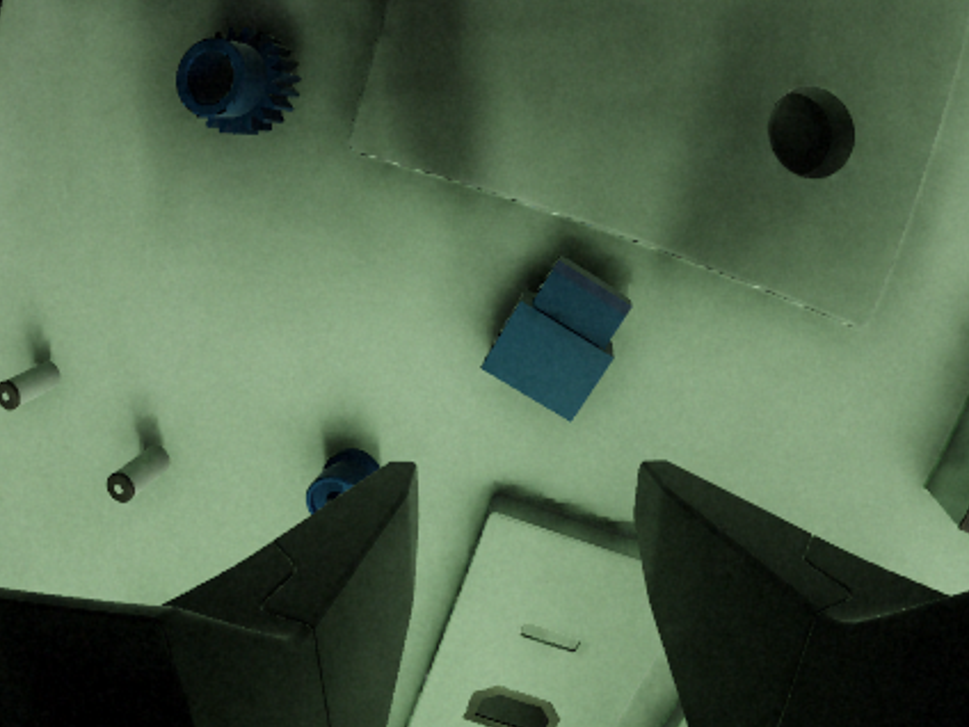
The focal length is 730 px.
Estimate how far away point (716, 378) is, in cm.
14.6
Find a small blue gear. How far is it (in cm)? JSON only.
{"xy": [238, 101], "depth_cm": 12.6}
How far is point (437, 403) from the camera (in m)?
0.159
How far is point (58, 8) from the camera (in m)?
0.144
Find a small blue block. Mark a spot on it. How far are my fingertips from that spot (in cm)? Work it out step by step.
Where the fingertips would meet: pixel (527, 495), depth: about 10.8 cm
Small blue block: pixel (577, 314), depth: about 13.6 cm
Ahead = object depth - fingertip depth = 13.6 - 10.8 = 2.8 cm
Right of the fingertips: about 1.2 cm
Down from the fingertips: about -3.0 cm
Total distance = sqrt(ahead^2 + right^2 + down^2) = sqrt(2.8^2 + 1.2^2 + (-3.0)^2) = 4.3 cm
